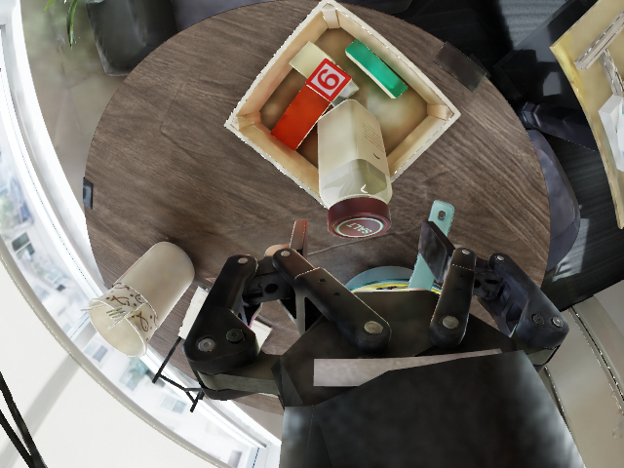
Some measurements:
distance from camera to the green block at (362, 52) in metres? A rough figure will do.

0.18 m

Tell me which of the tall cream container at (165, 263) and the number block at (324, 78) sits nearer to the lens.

The number block

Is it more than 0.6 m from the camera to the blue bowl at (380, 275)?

No

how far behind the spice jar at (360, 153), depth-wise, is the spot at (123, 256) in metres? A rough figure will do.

0.21 m

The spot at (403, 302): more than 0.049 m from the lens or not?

Yes

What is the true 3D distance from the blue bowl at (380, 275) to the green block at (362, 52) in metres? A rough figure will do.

0.20 m

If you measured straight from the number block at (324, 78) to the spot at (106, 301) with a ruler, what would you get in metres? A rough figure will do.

0.29 m

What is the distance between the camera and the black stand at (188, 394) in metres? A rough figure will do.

0.39 m

